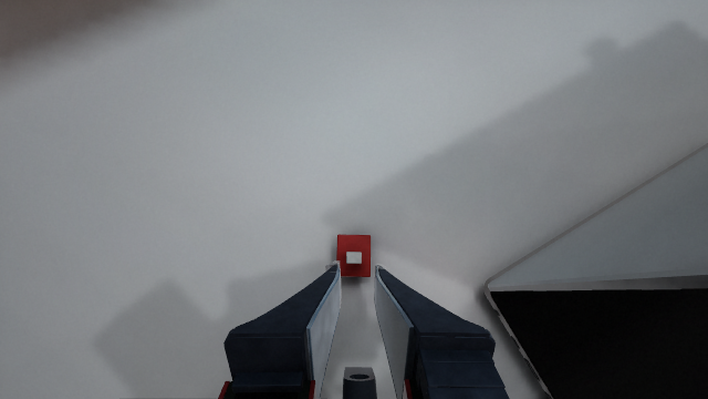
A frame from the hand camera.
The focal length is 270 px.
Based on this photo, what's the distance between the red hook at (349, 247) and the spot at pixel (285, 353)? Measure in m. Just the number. 0.102
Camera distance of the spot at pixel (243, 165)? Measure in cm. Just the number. 21.8
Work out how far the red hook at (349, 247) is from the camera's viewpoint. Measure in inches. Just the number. 7.6
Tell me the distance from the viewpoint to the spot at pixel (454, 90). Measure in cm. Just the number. 23.2
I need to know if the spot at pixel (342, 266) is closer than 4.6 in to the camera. No.
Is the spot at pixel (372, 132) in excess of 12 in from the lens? No.
